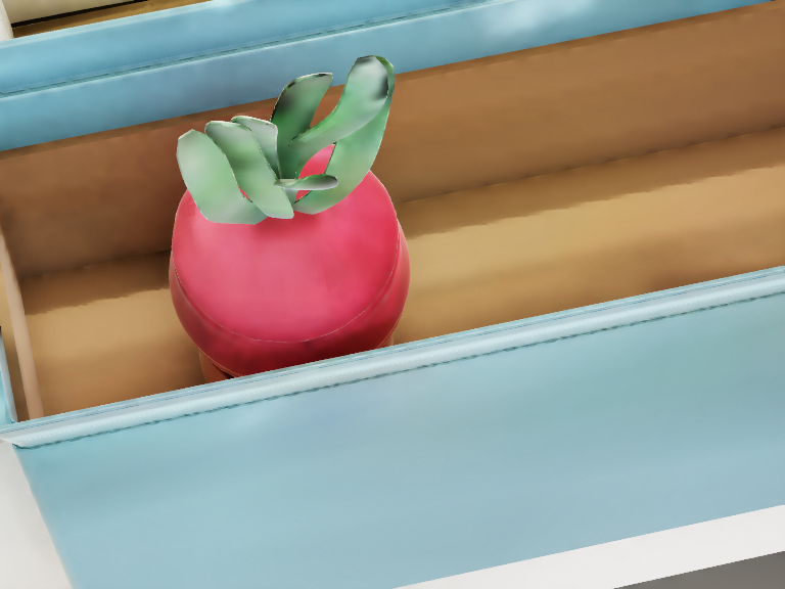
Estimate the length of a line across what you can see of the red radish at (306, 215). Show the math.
Actual size ~ 4.6 cm
Opposite edges: (173, 226), (394, 208)
Size in the image = sqrt((394 - 173)**2 + (226 - 208)**2) = 222 px
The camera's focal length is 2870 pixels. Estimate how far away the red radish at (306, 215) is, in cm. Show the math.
Distance from the camera = focal length * actual size / size in the image = 2870 * 4.6 / 222 = 59.5 cm
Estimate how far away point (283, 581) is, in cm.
65.4
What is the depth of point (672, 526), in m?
0.676
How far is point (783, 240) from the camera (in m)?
0.656
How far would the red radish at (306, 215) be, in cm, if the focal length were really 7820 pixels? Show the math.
Distance from the camera = focal length * actual size / size in the image = 7820 * 4.6 / 222 = 162.0 cm
